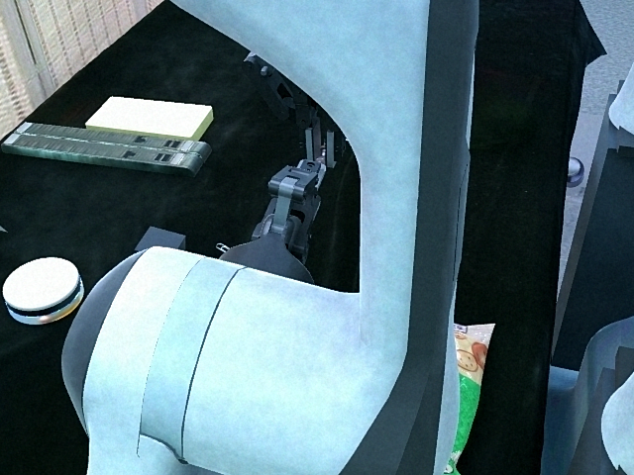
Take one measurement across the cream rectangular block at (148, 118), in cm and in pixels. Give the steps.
True size ≈ 15.7 cm
Edges: (95, 113), (209, 124)
Size in pixels = √((209 − 95)² + (124 − 113)²) = 115 px
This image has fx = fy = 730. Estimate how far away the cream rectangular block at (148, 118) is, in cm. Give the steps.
Depth = focal length × true size / size in pixels = 730 × 15.7 / 115 = 99.7 cm
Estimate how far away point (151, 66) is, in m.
1.13
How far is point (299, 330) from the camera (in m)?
0.31
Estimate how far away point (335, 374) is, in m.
0.30
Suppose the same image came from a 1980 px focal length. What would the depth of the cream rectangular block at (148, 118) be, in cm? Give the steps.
Depth = focal length × true size / size in pixels = 1980 × 15.7 / 115 = 270.3 cm
